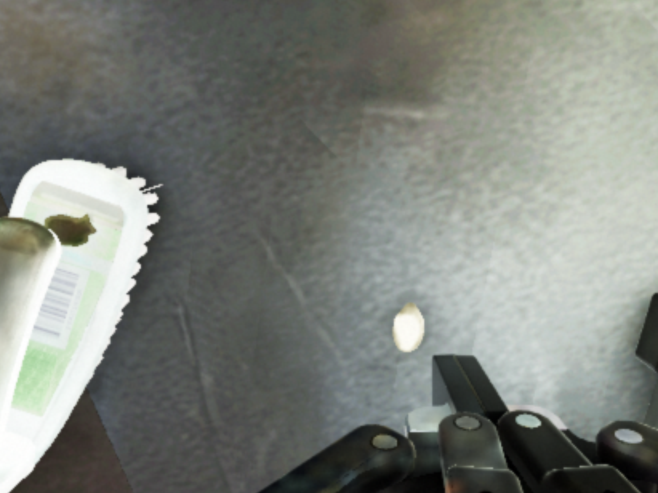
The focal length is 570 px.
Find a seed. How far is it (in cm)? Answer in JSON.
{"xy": [410, 335], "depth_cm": 20.8}
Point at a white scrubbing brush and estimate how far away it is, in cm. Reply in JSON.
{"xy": [55, 276], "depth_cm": 17.7}
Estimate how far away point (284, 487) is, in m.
0.099
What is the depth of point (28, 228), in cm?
14.4
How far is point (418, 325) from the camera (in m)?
0.208
